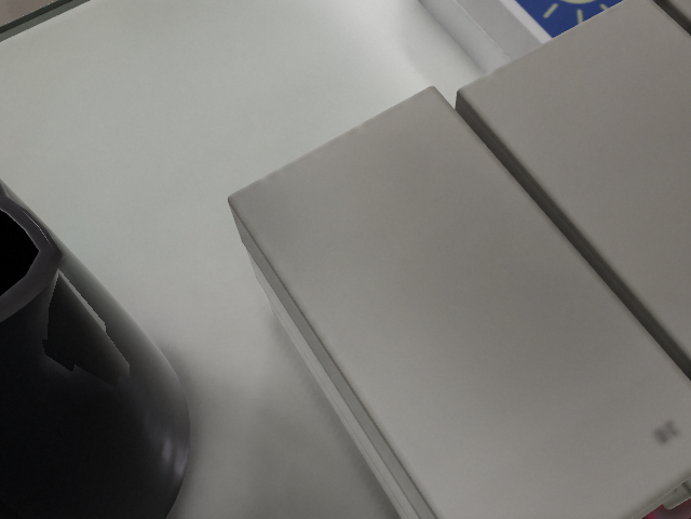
Going by depth from the camera, is the spot at pixel (x=678, y=388) the nearer one relative to the spot at pixel (x=144, y=514)?
A: Yes
B: No
A
the depth at the flat white box at (x=454, y=406)?
A: 7.5 centimetres
B: 50.5 centimetres
C: 14.1 centimetres
D: 26.7 centimetres
D
Find out if the spot at pixel (x=682, y=76) is farther than 20 centimetres from the camera
A: Yes
B: No
A
Camera distance of the spot at pixel (x=16, y=421)?
A: 12.8 centimetres
B: 25.2 centimetres
B
What's the z-distance of the spot at pixel (x=344, y=325) from the camera?
A: 55.7 centimetres
B: 28.2 centimetres
B
